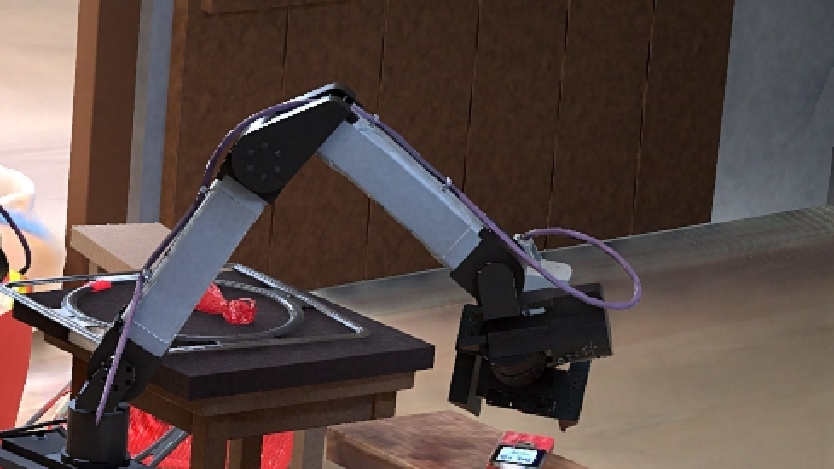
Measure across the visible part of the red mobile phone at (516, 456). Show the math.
Actual span ≈ 5.8 cm
Edge pixels: (491, 453), (547, 461)
Apparent span = √((547 - 491)² + (461 - 453)²) = 57 px
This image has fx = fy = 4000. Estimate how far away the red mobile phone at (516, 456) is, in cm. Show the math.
Depth = focal length × actual span / apparent span = 4000 × 5.8 / 57 = 407.0 cm
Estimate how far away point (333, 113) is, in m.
3.84
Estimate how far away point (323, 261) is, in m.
5.93
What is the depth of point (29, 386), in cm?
538.9
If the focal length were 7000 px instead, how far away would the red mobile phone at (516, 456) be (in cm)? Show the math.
Depth = focal length × actual span / apparent span = 7000 × 5.8 / 57 = 712.3 cm
